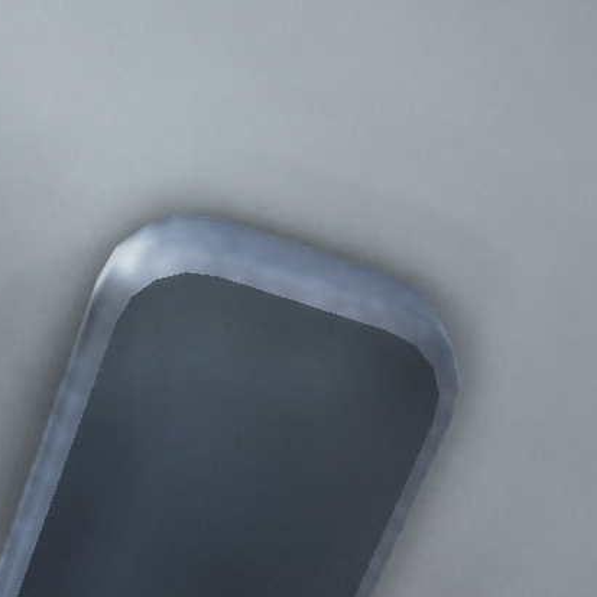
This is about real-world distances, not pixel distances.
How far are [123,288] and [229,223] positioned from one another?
0.011m

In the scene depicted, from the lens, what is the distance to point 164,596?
10.7cm

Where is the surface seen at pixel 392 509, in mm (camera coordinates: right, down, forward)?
(7, 17, 106)

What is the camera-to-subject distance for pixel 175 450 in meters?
0.102

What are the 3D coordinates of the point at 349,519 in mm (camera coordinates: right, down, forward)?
(4, 17, 106)

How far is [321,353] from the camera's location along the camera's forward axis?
100 millimetres

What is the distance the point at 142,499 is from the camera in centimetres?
10.4

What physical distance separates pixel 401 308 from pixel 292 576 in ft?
0.080

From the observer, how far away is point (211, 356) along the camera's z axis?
3.90 inches

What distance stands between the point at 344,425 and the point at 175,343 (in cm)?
1.5

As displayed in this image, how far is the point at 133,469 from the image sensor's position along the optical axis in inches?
4.03

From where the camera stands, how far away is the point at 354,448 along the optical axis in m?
0.103

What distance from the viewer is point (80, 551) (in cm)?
10.5

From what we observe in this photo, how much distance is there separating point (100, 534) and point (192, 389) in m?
0.015

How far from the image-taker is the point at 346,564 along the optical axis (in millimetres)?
107

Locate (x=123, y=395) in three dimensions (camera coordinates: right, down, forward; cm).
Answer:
(-1.4, 0.7, 10.0)

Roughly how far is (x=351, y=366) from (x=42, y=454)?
0.026m
